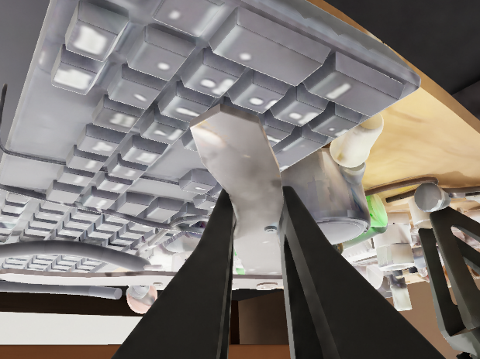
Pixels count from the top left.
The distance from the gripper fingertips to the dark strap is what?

18.7 cm.

